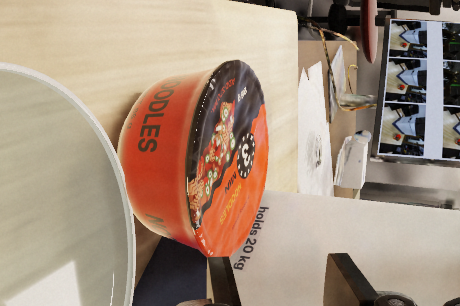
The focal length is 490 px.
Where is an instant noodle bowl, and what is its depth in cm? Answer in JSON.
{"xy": [175, 178], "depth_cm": 29.3}
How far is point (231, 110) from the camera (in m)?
0.328
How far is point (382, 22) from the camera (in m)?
1.889
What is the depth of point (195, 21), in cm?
43.4
